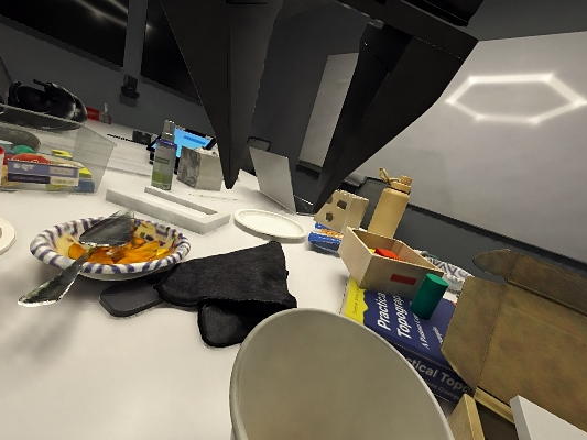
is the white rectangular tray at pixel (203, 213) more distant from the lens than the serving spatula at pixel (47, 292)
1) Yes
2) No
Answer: 1
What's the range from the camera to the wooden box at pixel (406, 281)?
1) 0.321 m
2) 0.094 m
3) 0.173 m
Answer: 1
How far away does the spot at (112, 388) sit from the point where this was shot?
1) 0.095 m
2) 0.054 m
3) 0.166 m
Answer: 3
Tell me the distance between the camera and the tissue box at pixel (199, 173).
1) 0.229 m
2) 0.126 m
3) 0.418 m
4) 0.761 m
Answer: 4
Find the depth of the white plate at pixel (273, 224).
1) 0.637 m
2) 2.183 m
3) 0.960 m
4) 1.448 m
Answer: 1
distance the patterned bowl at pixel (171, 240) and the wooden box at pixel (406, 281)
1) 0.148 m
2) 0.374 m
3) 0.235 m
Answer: 2
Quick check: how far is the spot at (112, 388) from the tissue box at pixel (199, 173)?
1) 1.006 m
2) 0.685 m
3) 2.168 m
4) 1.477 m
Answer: 2
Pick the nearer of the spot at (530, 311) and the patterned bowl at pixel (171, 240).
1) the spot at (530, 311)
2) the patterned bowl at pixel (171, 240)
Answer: 1
